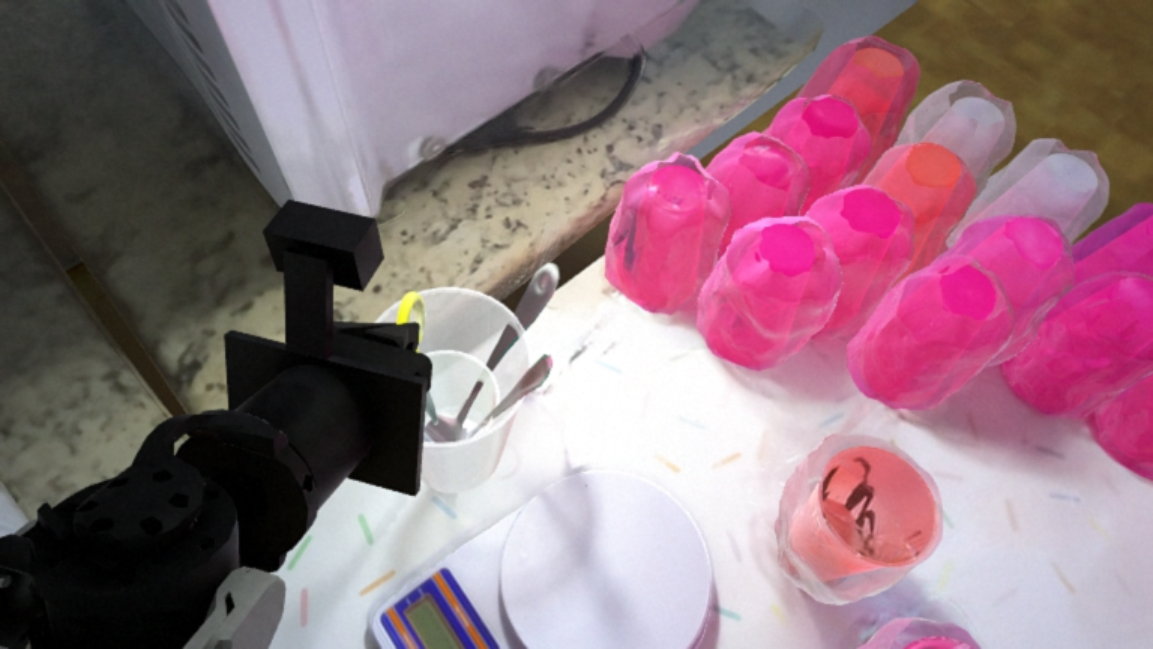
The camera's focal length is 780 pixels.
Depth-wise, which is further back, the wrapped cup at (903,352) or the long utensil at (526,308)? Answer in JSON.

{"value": "wrapped cup"}

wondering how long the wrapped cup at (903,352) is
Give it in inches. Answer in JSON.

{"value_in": 5.2}

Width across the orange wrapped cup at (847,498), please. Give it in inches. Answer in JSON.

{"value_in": 4.7}

